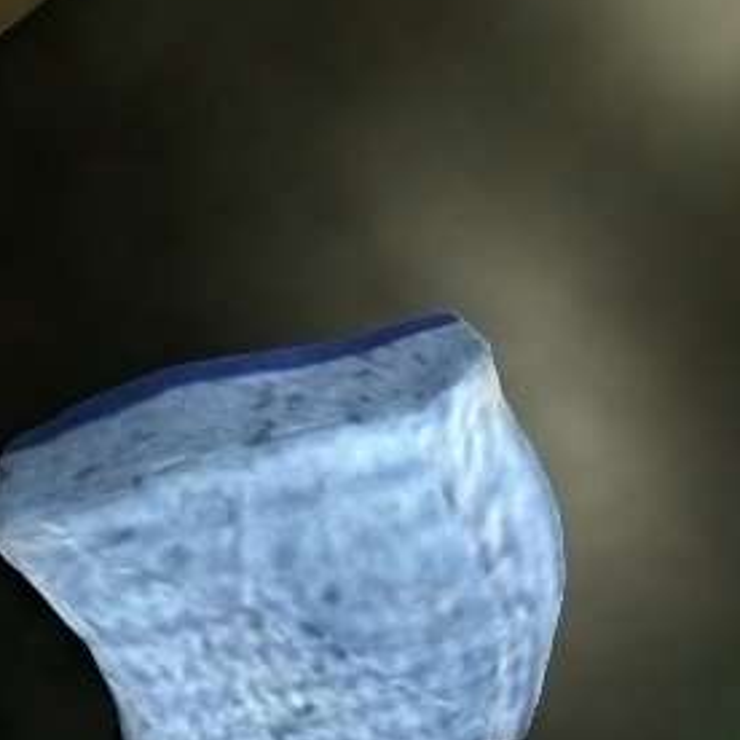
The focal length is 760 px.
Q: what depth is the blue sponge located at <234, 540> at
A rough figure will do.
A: 9 cm
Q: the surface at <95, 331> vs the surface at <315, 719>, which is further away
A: the surface at <95, 331>
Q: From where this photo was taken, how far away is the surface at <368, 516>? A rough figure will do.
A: 8 cm
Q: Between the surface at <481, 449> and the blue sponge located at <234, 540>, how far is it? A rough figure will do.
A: 3 cm
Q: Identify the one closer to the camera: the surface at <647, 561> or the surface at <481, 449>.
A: the surface at <481, 449>
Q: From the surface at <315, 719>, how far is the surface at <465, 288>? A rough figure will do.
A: 7 cm
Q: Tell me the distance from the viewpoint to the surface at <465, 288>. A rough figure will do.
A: 13 cm
